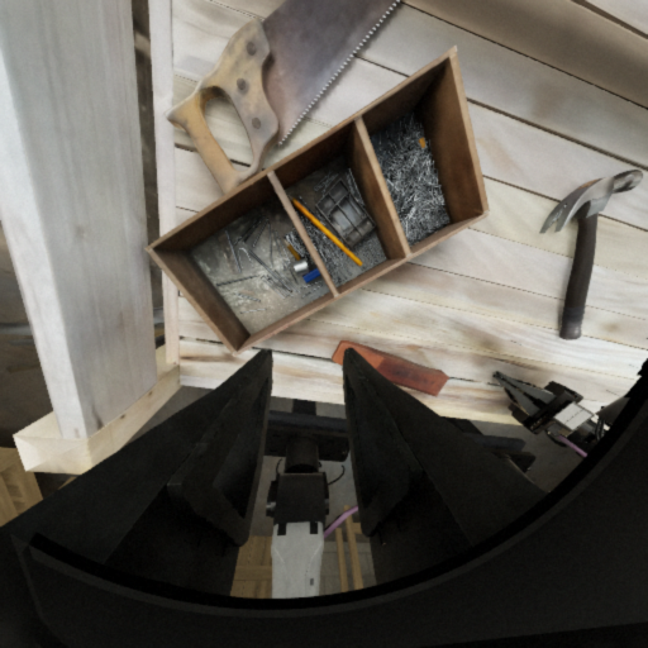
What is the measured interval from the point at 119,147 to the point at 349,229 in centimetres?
25.6

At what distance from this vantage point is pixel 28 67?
12.4cm

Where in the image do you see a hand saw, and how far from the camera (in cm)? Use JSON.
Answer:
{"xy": [279, 51], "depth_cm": 22.1}

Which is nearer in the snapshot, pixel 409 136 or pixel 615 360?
pixel 409 136

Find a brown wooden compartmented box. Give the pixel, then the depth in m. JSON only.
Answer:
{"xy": [441, 84], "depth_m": 0.206}

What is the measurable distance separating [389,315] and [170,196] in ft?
1.240

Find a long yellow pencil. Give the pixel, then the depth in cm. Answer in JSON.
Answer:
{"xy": [320, 225], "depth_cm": 27.8}

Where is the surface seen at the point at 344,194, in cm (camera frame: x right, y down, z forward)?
(2.9, -17.8, 26.3)

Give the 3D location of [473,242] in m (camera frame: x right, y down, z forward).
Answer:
(0.248, -0.135, 0.317)

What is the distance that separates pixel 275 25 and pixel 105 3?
15.5 centimetres

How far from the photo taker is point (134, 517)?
1.12 inches

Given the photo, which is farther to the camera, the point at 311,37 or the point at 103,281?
the point at 311,37

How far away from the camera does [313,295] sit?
0.321 m

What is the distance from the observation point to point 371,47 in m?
0.234

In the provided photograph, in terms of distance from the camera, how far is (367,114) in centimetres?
20.1

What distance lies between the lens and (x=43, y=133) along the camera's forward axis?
0.135 meters

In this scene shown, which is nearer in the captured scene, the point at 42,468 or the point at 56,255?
the point at 56,255

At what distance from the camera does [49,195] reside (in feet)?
0.473

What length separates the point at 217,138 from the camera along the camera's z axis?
250 mm

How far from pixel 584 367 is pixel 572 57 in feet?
1.757

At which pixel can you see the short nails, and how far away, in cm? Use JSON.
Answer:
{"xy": [423, 153], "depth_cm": 26.1}
